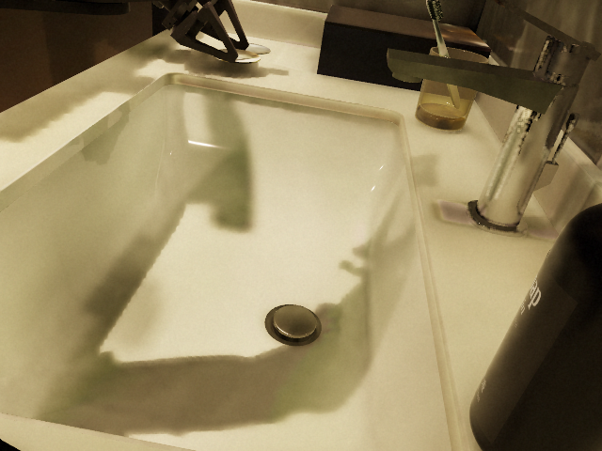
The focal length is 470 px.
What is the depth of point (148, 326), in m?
0.468
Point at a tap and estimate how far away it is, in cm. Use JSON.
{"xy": [529, 90], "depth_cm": 34.8}
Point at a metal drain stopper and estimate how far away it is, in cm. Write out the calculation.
Location: (296, 319)
Edge pixels: (265, 325), (321, 325)
Apparent span = 321 - 265 = 56 px
True span ≈ 6.3 cm
Distance = focal length · true span / apparent span = 470 · 6.3 / 56 = 52.9 cm
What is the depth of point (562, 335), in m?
0.178
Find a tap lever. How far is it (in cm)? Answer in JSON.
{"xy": [558, 33], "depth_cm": 32.8}
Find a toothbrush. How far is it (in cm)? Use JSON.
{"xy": [435, 7], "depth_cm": 51.3}
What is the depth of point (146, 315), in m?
0.479
